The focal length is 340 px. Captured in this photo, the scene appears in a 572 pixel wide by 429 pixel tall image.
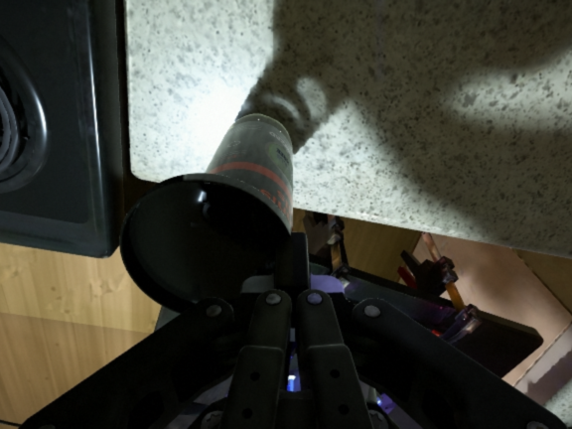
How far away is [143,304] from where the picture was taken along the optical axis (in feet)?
5.653

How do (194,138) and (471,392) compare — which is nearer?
(471,392)

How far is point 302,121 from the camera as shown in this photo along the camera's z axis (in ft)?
1.201

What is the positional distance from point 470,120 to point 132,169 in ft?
1.238

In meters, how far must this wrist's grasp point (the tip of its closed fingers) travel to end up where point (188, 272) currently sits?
0.052

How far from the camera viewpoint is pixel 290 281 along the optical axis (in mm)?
123

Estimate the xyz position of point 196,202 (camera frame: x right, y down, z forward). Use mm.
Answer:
(-38, -5, 145)

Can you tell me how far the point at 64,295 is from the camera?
169.9 centimetres

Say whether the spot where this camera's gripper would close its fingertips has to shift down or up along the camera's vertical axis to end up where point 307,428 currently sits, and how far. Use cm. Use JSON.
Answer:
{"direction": "down", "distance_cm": 3.3}

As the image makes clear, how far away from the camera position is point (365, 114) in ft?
1.184

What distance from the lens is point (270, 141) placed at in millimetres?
288

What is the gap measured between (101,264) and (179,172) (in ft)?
4.679

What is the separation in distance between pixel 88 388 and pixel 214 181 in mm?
77

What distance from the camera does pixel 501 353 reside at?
1.881 feet

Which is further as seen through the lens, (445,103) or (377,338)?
(445,103)

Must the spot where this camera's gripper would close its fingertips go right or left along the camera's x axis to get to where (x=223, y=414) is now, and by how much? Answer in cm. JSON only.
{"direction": "left", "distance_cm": 1.7}

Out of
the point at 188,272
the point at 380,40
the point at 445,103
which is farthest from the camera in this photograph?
the point at 445,103

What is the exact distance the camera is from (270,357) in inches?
3.52

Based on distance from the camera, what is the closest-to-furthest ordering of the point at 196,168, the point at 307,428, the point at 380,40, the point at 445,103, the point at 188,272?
the point at 307,428 → the point at 188,272 → the point at 380,40 → the point at 445,103 → the point at 196,168

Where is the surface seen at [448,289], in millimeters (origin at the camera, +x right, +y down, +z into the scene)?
(260, 120, 548)

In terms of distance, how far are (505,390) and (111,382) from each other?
0.099m

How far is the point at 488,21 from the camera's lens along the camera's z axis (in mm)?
314

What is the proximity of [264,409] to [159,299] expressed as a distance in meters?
0.106

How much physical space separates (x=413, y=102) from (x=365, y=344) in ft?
1.020

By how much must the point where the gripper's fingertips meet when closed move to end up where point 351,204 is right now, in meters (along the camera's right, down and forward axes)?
(0.076, -0.030, 0.259)

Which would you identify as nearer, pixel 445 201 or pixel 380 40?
pixel 380 40

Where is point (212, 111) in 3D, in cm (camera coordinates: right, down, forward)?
(-7.8, -10.8, 36.2)
